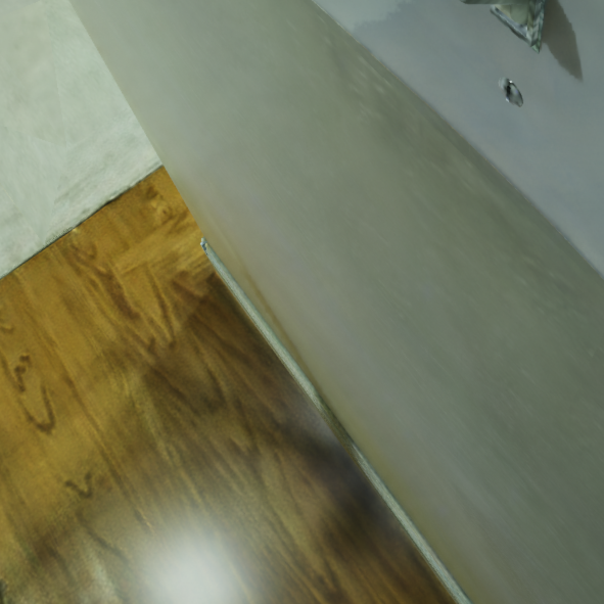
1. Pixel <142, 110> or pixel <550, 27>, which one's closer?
Pixel <550, 27>.
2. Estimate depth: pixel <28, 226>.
Approximately 169.0 cm.
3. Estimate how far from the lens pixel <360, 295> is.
Approximately 44.8 cm.
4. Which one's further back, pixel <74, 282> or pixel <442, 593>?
Pixel <74, 282>.
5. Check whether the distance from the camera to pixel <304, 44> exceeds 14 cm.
Yes.
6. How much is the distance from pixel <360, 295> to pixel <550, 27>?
Approximately 32.1 cm.
